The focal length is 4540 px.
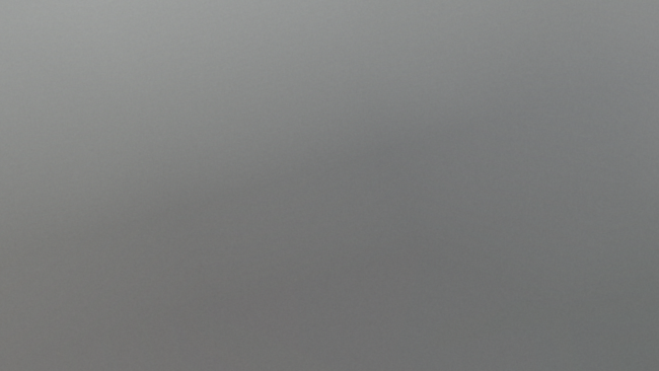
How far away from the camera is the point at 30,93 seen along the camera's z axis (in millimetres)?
525

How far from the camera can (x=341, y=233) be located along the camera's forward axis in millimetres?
558

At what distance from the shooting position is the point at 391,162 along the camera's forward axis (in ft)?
1.800

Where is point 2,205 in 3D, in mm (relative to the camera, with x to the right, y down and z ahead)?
(-39, 2, 540)

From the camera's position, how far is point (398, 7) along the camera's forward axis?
0.525m

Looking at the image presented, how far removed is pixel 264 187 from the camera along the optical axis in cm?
54.7

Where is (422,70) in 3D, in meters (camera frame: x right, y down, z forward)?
(0.011, -0.014, 0.535)

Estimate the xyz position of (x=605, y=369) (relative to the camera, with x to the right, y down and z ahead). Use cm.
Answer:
(3.6, 2.4, 59.3)

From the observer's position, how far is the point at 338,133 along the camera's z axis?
54.2 cm

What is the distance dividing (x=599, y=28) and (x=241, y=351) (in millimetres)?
69

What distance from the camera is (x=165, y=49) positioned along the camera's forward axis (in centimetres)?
52.3

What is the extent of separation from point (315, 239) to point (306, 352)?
0.024 meters

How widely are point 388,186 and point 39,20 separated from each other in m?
0.058

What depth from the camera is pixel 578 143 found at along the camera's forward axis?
1.814ft

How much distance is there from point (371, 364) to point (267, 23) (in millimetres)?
73

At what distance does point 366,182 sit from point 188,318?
0.104 feet

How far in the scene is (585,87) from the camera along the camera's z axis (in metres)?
0.544

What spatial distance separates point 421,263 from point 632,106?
3.6 centimetres
